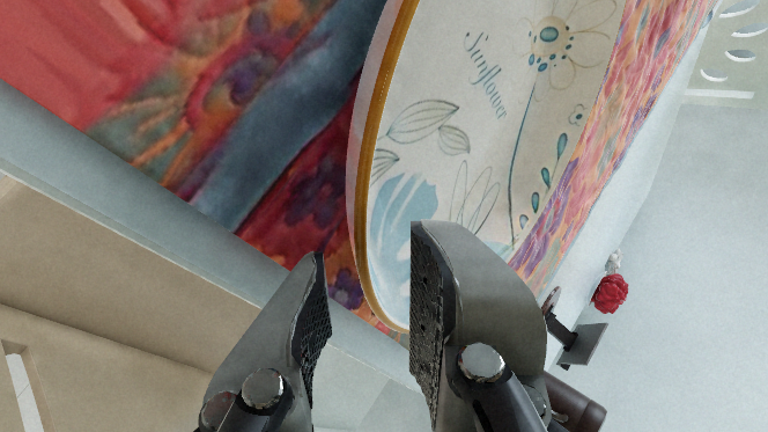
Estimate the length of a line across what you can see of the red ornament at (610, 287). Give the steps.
Physical size ≈ 10.5 cm
Endpoints: (600, 311), (617, 273)
Size in the image = √((617 - 600)² + (311 - 273)²) = 42 px
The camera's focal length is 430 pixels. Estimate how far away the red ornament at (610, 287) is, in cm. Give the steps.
Distance from the camera = focal length · physical size / size in the image = 430 · 10.5 / 42 = 107.5 cm
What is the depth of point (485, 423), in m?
0.070
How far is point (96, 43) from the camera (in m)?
0.086
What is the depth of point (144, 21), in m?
0.090
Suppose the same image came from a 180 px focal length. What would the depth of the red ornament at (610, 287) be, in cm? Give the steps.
Distance from the camera = focal length · physical size / size in the image = 180 · 10.5 / 42 = 45.0 cm
